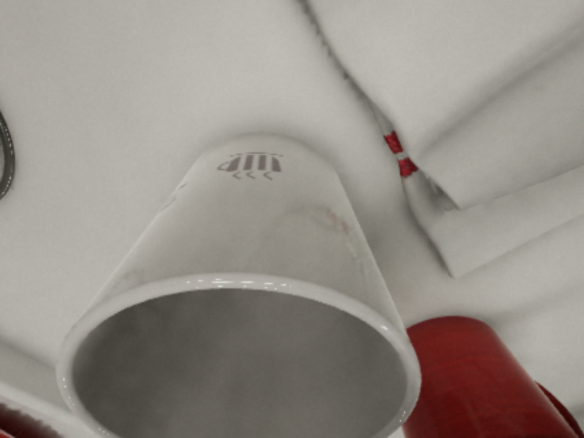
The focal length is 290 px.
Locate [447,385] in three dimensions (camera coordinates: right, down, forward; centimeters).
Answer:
(8.3, 9.0, 15.5)

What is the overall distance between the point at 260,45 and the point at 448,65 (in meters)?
0.066

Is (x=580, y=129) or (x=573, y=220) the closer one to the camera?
(x=580, y=129)

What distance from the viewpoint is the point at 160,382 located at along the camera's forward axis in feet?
0.295

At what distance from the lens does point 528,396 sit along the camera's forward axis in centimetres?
14.5

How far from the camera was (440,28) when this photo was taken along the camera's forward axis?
0.094m

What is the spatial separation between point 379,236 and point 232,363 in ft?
0.318

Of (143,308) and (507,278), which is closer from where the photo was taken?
(143,308)

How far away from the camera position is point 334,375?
0.098 meters

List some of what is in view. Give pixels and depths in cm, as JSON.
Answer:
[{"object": "white mug", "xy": [252, 301], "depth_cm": 14.1}]

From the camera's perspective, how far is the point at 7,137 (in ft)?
0.397

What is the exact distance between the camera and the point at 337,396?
0.304ft

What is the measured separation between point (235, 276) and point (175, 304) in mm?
81

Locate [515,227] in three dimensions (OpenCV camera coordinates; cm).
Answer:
(11.4, 0.5, 15.1)

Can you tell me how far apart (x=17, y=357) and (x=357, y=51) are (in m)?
0.279

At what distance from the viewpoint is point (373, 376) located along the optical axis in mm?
83

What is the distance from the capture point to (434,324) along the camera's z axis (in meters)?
0.185
